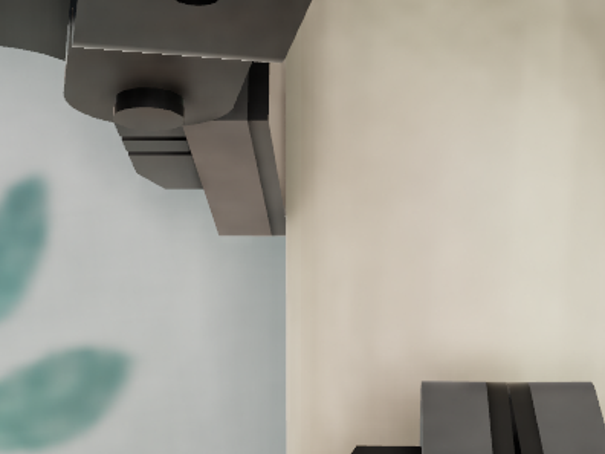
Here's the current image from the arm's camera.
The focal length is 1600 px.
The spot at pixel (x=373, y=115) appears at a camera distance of 14.1 cm.
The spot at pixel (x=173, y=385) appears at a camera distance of 19.6 cm.
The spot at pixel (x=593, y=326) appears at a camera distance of 14.3 cm.
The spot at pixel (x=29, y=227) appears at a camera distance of 19.4 cm.
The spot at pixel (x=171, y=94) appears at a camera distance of 11.1 cm.
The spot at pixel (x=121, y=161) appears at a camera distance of 19.3 cm.
